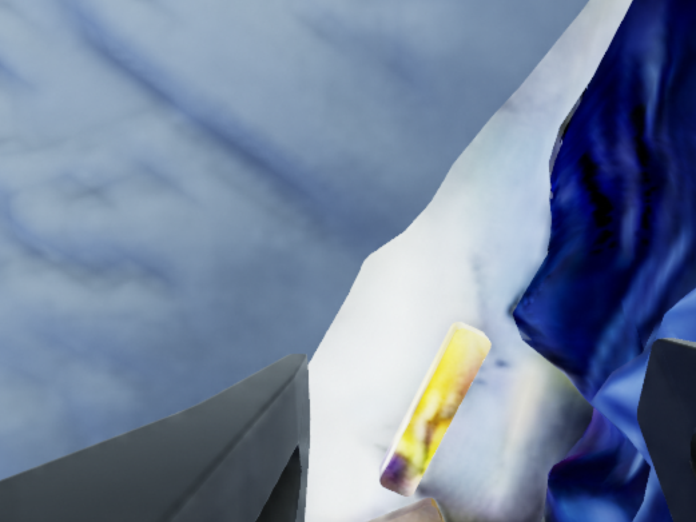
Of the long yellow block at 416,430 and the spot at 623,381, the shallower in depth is the spot at 623,381.
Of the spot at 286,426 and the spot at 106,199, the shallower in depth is the spot at 286,426.
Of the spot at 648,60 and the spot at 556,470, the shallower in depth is the spot at 648,60.
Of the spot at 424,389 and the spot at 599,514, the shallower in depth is the spot at 599,514.
